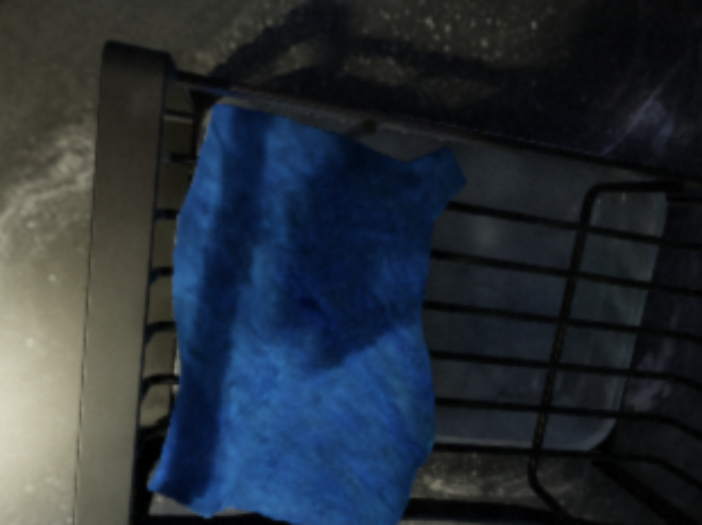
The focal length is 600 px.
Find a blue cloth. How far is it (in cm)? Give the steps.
Pixel: (306, 329)
Edge pixels: (282, 520), (329, 131)
Apparent span = sqrt((329 - 282)**2 + (520 - 131)**2) = 392 px
Physical span ~ 9.9 cm
Depth = focal length * physical span / apparent span = 600 * 9.9 / 392 = 15.2 cm
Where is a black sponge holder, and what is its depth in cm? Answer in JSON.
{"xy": [130, 123], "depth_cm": 10.3}
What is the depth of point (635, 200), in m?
0.218
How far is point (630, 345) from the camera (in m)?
0.219
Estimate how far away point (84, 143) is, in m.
0.184
